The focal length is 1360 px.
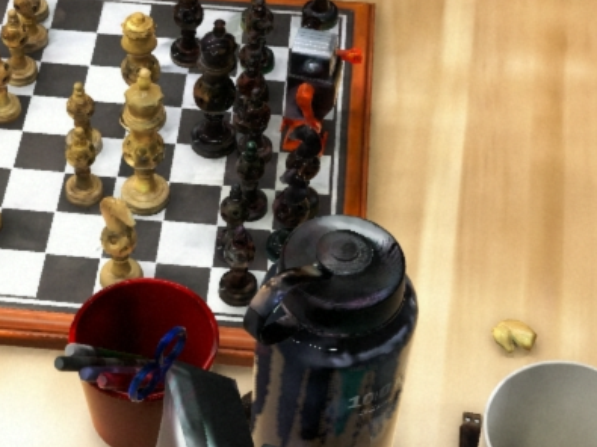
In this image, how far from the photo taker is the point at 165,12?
1137mm

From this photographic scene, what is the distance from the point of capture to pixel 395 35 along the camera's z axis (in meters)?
1.16

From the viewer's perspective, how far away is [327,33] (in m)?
0.99

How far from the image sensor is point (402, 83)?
112.4cm

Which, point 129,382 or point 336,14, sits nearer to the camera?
point 129,382

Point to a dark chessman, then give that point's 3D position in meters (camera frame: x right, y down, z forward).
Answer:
[296,209], at (-0.001, -0.010, 0.929)

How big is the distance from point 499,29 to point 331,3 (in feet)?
0.49

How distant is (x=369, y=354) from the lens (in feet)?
2.39

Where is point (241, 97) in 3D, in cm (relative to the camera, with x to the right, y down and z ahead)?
(-4.5, -9.9, 106.3)

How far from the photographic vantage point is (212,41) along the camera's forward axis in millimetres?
958

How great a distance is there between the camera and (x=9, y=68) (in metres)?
1.02

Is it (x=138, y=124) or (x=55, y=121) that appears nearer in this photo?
(x=138, y=124)

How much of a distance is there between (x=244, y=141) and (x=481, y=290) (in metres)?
0.21

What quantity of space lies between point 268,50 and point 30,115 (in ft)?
0.65

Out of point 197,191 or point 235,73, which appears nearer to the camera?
point 197,191

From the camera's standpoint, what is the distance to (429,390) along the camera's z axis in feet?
3.04

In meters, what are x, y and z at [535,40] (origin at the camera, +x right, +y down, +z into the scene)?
(0.202, -0.156, 1.168)

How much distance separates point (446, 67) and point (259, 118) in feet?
0.71
